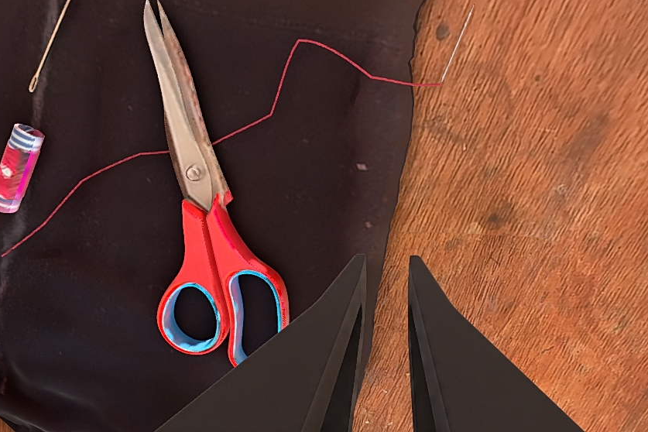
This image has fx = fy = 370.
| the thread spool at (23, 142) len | 5.0 cm |
